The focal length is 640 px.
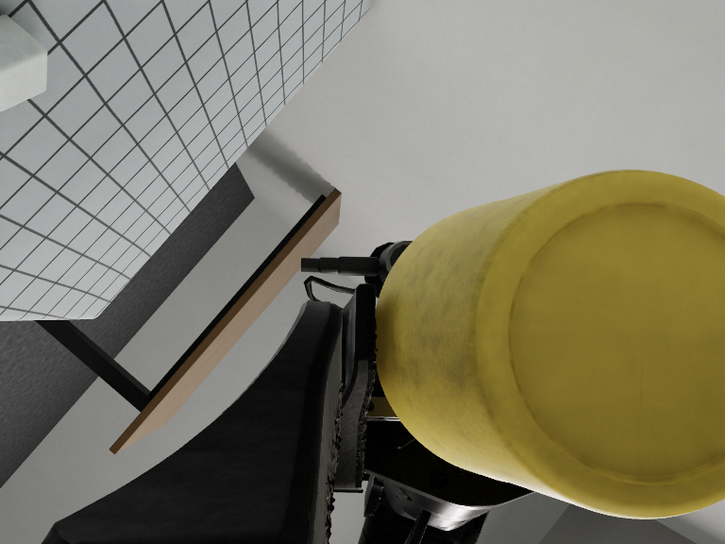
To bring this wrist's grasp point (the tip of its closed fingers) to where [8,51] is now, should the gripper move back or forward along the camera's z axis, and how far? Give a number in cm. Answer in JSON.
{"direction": "forward", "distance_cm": 21.5}

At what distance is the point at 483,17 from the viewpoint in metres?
0.717

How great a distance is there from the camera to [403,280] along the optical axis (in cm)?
15.7

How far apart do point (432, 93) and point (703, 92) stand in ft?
1.522

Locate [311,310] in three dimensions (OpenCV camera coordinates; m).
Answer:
(-0.009, 0.006, 0.107)

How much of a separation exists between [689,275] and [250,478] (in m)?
0.077

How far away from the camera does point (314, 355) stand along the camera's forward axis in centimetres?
9.1

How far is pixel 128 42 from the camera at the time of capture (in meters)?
0.463

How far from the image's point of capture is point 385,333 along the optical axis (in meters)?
0.161

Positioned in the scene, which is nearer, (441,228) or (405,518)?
(441,228)

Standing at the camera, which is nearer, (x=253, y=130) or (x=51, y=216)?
(x=51, y=216)

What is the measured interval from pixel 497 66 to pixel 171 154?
0.405 m

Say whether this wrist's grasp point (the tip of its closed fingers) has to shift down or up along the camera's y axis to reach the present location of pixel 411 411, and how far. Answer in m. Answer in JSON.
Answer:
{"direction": "down", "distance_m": 0.021}

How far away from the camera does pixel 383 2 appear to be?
2.789ft

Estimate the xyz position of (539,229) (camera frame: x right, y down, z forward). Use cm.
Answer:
(2.8, -0.7, 10.0)

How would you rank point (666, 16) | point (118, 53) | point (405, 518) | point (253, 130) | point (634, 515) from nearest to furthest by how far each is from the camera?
point (634, 515) < point (405, 518) < point (118, 53) < point (666, 16) < point (253, 130)

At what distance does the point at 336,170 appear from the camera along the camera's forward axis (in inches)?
74.51

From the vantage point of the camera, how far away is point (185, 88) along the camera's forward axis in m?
0.590

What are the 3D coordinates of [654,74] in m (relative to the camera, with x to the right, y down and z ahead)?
(0.275, -0.186, 0.598)

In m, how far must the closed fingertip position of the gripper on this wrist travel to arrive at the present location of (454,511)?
0.144

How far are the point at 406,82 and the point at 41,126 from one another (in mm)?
669

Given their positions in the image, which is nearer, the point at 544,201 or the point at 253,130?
the point at 544,201

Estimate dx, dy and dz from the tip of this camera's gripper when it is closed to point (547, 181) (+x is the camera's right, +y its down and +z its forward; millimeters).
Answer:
(237, -147, 828)

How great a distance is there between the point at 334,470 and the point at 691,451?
0.056m

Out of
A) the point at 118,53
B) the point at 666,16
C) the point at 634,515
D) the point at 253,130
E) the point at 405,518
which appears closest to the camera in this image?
the point at 634,515

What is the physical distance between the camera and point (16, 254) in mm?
547
